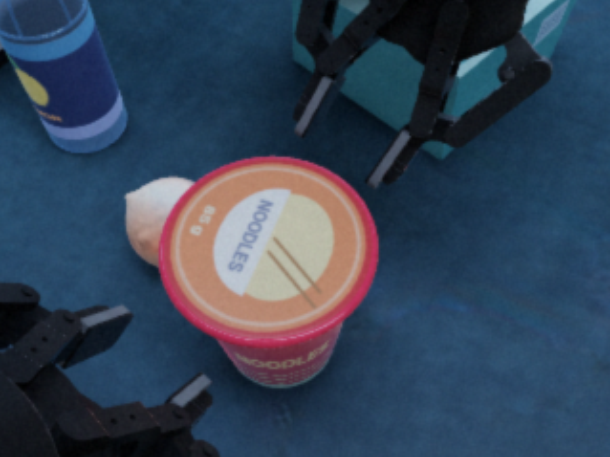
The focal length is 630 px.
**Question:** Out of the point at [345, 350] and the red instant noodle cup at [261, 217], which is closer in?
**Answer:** the red instant noodle cup at [261, 217]

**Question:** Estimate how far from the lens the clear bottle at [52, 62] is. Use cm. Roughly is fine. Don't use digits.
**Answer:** forty-three centimetres

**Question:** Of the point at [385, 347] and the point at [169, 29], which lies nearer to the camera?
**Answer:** the point at [385, 347]

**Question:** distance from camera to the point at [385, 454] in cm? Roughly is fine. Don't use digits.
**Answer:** thirty-nine centimetres

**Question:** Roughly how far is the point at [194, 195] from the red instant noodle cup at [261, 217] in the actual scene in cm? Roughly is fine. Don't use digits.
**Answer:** four centimetres

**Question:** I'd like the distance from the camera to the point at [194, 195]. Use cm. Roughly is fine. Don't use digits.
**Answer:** thirty-three centimetres

